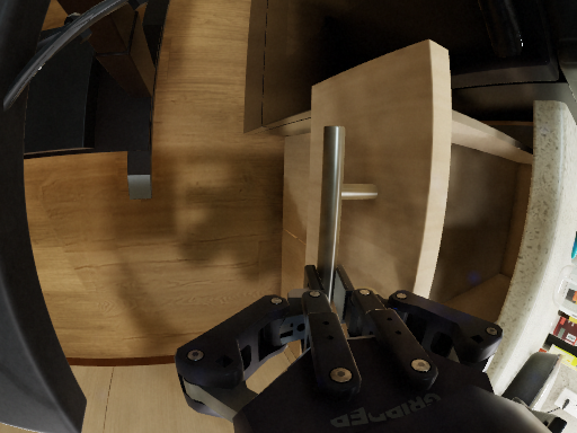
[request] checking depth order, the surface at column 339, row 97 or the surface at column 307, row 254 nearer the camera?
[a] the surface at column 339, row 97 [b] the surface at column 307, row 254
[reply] a
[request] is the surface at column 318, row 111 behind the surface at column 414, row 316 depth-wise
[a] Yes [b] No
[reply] a
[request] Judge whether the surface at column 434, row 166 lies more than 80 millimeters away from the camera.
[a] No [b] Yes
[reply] b
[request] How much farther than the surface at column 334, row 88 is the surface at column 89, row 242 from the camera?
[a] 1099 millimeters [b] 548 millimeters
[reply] b
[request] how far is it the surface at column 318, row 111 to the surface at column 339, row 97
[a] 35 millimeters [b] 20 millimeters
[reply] a
